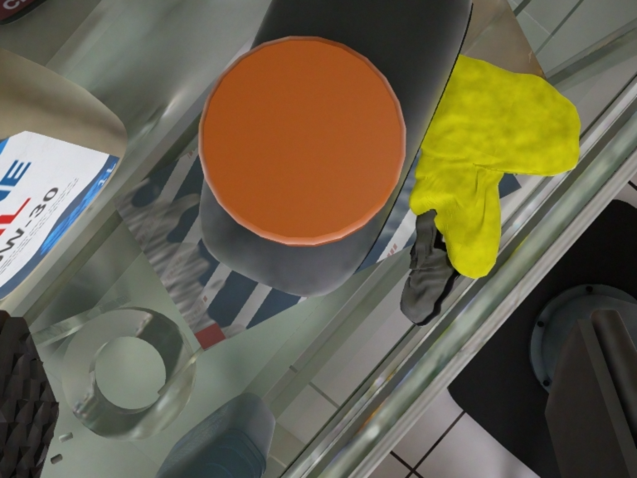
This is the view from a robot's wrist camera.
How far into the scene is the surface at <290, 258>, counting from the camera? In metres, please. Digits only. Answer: 0.197
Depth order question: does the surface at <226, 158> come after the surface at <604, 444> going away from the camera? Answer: yes
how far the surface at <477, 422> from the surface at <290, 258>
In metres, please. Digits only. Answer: 1.141
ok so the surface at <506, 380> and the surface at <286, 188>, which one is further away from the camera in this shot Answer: surface at <506, 380>
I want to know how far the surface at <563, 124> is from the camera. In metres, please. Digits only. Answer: 0.377
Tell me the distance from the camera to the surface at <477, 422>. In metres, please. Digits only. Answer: 1.262
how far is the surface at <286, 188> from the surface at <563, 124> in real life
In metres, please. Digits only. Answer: 0.262
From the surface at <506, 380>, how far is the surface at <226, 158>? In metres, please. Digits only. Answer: 1.183
